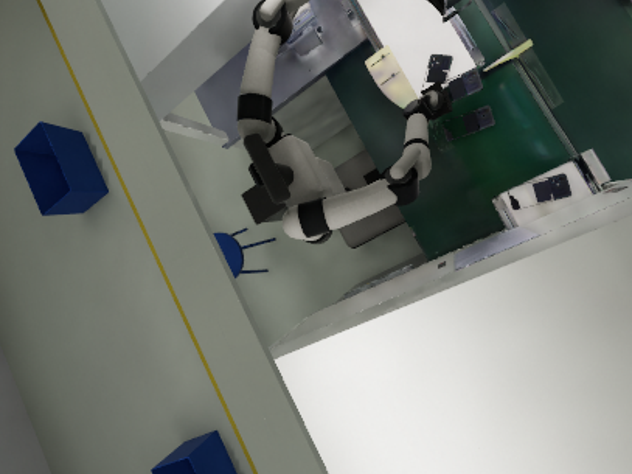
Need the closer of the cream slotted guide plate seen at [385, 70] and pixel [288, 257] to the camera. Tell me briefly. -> That's the cream slotted guide plate seen at [385, 70].
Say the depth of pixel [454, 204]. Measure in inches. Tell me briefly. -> I'd say 51.5 inches.
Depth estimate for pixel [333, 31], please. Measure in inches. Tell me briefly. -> Its depth is about 54.6 inches.
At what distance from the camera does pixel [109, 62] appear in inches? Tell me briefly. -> About 21.0 inches from the camera.
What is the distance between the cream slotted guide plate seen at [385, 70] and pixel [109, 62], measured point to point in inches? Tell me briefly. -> ~38.3 inches
